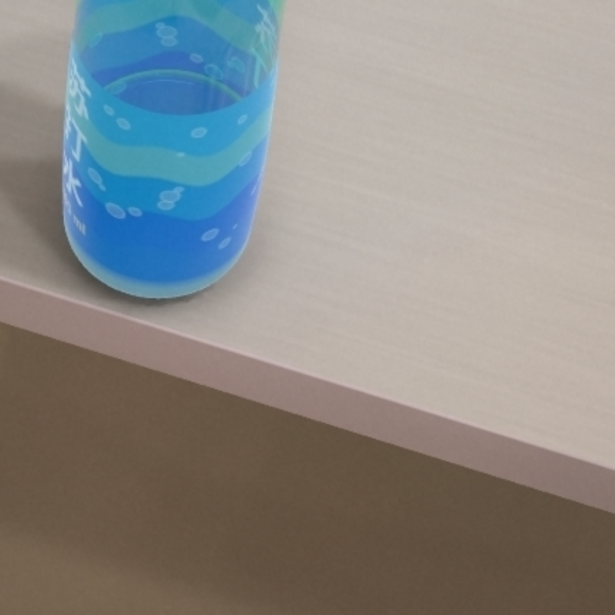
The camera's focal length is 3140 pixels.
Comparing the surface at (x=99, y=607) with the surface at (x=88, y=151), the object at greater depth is the surface at (x=99, y=607).
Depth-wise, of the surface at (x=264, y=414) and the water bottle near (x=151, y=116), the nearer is the water bottle near (x=151, y=116).
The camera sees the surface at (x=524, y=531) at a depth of 1.29m.
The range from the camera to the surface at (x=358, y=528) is 1.28m.
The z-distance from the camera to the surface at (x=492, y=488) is 1.30m.
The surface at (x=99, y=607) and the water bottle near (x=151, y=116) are 0.42m apart.
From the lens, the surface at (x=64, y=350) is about 1.32m away.
